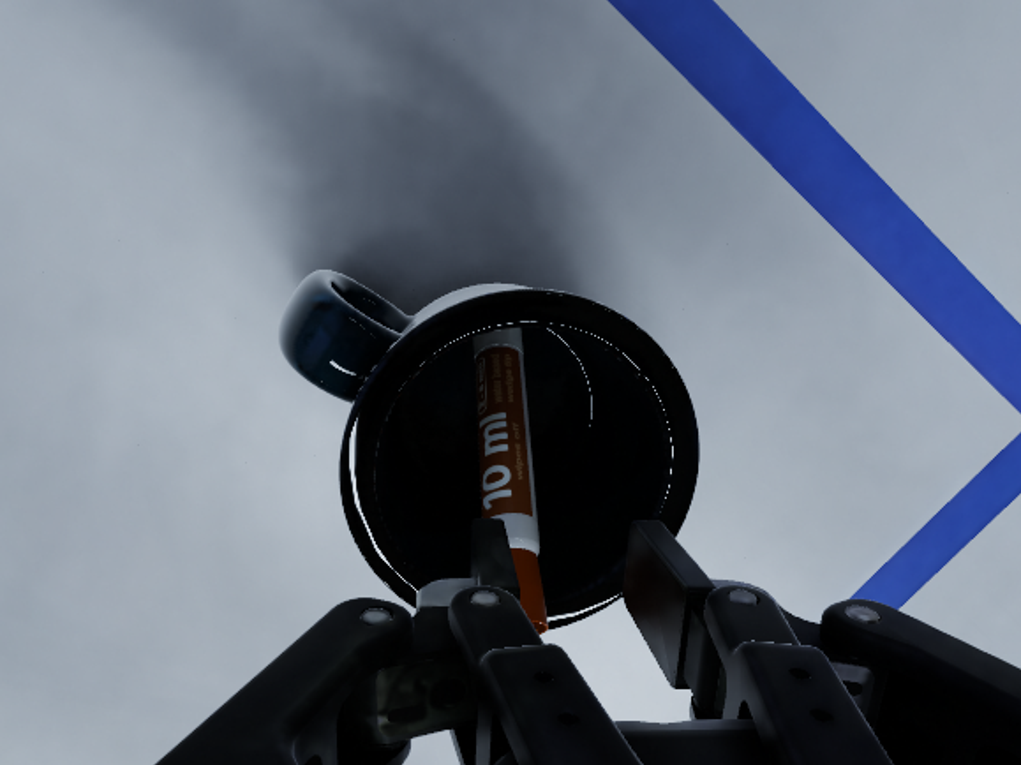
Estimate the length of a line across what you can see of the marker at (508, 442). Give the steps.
Real span ≈ 1.7 cm
Edge pixels: (477, 446), (530, 441)
Span in the image = sqrt((530 - 477)^2 + (446 - 441)^2) = 53 px
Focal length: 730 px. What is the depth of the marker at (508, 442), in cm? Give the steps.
Depth = focal length * real span / span in the image = 730 * 1.7 / 53 = 23.4 cm
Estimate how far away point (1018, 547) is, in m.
0.333
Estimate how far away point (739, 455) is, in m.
0.310
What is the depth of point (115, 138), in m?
0.256
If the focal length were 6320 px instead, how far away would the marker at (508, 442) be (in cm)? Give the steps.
Depth = focal length * real span / span in the image = 6320 * 1.7 / 53 = 202.7 cm
